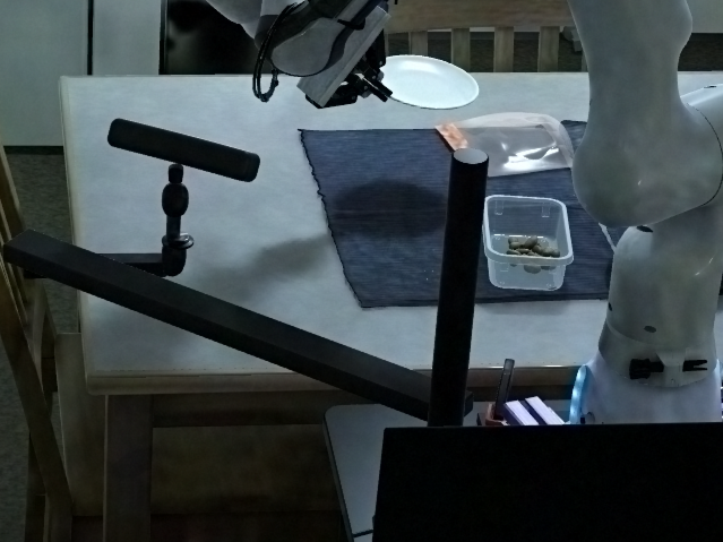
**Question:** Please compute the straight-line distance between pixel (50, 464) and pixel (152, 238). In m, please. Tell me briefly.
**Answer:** Straight-line distance, pixel (50, 464) to pixel (152, 238): 0.30 m.

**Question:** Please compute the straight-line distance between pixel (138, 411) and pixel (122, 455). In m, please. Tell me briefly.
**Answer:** Straight-line distance, pixel (138, 411) to pixel (122, 455): 0.06 m.

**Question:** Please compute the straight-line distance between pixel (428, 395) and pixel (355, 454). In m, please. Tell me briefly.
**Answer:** Straight-line distance, pixel (428, 395) to pixel (355, 454): 0.37 m.

